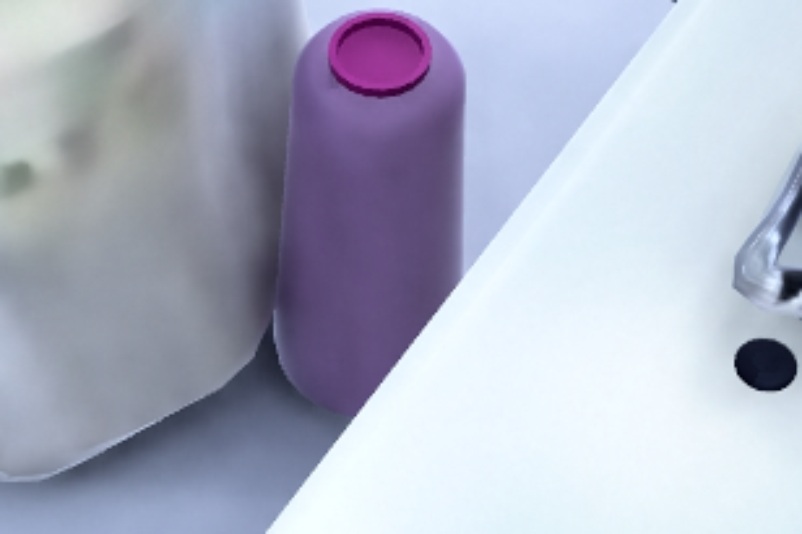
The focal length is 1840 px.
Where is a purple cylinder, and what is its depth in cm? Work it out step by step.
Position in the image: (360, 131)
Edges: (284, 205), (463, 219)
Size in pixels = sqrt((463 - 284)**2 + (219 - 205)**2) = 180 px
Actual size ~ 4.9 cm
Distance = focal length * actual size / size in pixels = 1840 * 4.9 / 180 = 50.1 cm
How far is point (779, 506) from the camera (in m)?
0.287
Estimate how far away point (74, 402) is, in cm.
51.2
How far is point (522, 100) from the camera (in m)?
0.622
